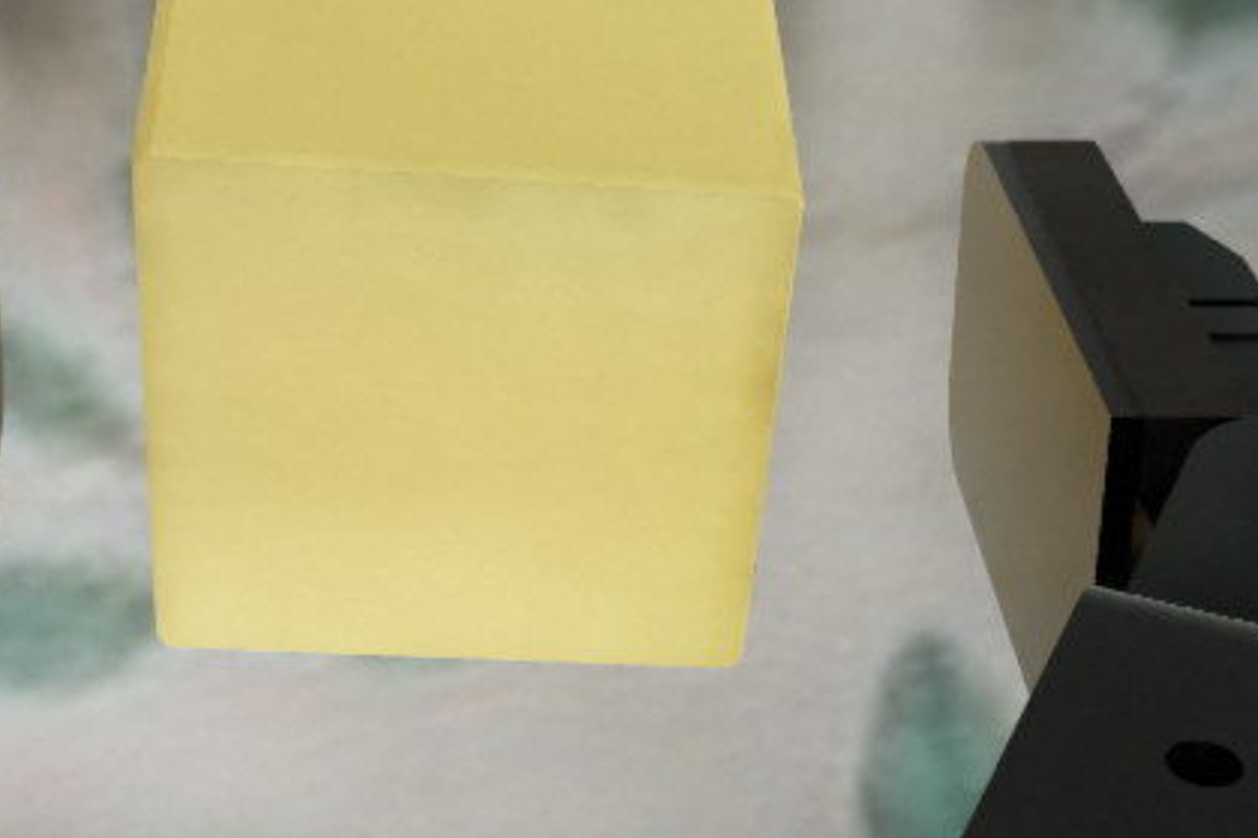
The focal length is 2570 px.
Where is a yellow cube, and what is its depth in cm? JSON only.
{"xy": [508, 310], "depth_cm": 13.7}
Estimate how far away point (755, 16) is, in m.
0.15
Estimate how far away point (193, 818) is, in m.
0.21
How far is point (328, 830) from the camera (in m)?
0.21
